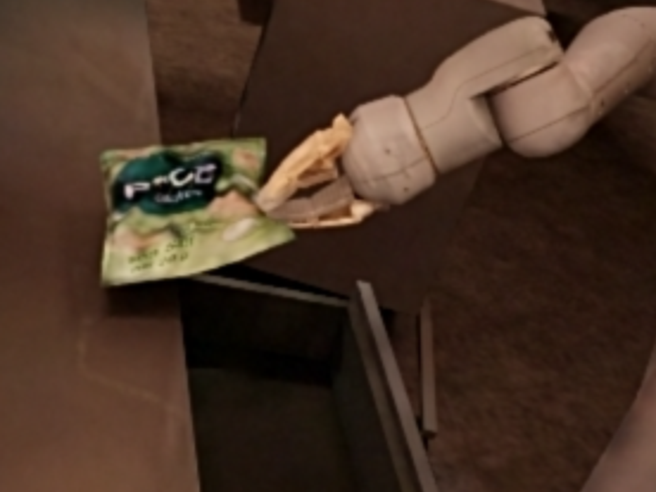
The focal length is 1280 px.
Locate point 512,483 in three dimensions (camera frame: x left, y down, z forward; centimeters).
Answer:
(-38.0, 49.3, 267.7)

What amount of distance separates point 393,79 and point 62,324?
4.944 ft

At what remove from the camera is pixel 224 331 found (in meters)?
1.62

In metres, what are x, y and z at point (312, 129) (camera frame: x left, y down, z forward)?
(0.033, -0.236, 2.619)

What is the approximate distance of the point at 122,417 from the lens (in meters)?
1.07

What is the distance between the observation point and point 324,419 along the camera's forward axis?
1.56m

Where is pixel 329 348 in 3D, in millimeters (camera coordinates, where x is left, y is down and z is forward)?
(-1, 132, 1663)

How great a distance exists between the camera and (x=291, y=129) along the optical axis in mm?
2621

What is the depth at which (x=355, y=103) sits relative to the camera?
258.9 centimetres

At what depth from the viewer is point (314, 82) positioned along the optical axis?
2570mm

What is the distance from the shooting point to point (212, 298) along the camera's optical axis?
1.59 m

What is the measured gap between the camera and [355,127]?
1.18m

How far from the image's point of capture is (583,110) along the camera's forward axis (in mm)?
1164
